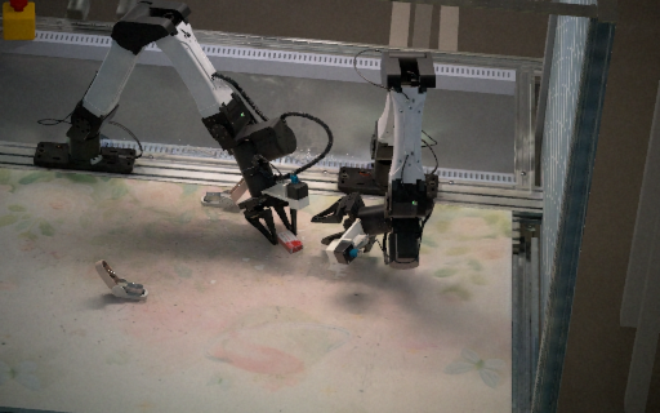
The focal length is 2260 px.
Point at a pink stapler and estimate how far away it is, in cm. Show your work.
Position in the image: (120, 285)
Endpoints: (95, 268), (142, 299)
Size in the image = sqrt((142 - 95)^2 + (299 - 268)^2) = 56 px
Physical size: about 10.6 cm
Depth = focal length * physical size / size in the image = 2260 * 10.6 / 56 = 427.8 cm
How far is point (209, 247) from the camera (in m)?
4.346
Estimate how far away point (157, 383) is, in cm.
402.2
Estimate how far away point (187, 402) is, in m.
3.988
